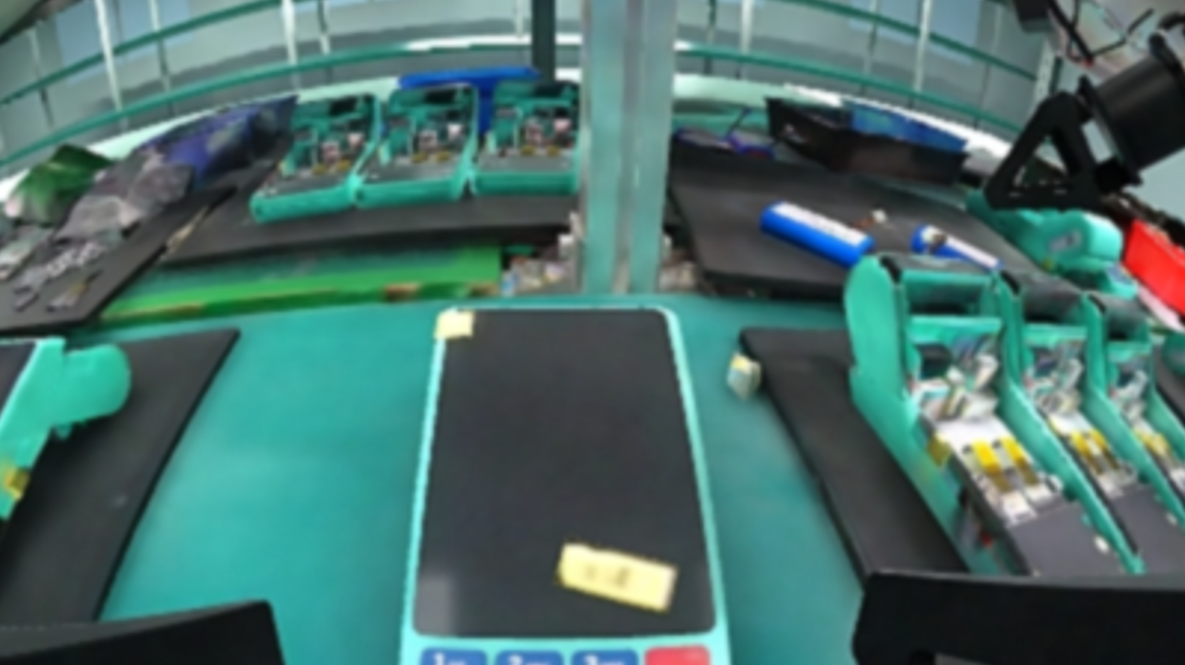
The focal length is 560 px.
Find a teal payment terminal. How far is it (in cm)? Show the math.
Location: (595, 500)
Opposite edges: (406, 567), (720, 567)
Size in the image = 720 - 406 = 314 px
Physical size ~ 7.3 cm
Depth = focal length * physical size / size in the image = 560 * 7.3 / 314 = 13.0 cm
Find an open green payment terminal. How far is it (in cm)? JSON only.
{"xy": [1150, 518], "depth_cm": 13.2}
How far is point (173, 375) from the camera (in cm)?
24.1
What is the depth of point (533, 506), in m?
0.133
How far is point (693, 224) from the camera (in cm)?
32.3
